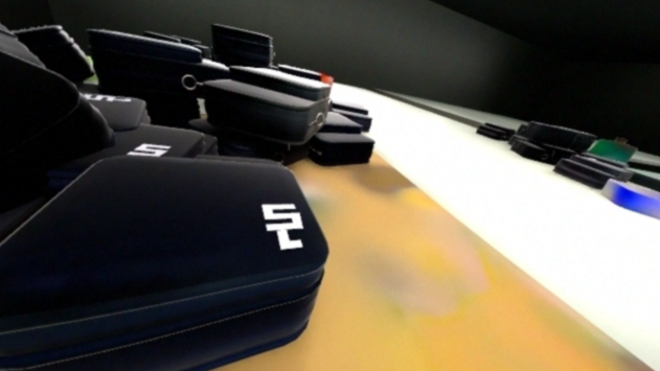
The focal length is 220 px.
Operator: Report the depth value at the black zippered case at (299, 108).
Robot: roughly 24.0 centimeters
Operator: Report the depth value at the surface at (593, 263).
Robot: roughly 29.6 centimeters
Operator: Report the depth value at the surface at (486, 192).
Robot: roughly 45.3 centimeters
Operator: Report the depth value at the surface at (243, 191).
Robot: roughly 14.6 centimeters
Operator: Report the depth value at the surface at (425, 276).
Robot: roughly 21.0 centimeters
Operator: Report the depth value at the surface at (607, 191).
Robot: roughly 60.6 centimeters
